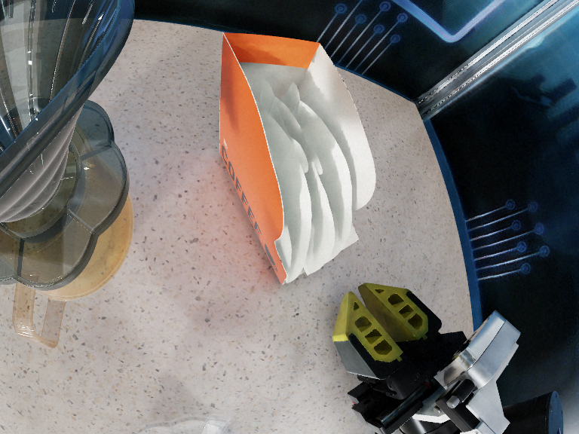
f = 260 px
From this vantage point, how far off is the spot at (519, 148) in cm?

roughly 31.2 cm

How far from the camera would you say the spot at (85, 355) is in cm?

roughly 12.8 cm

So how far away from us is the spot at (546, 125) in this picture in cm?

roughly 26.2 cm

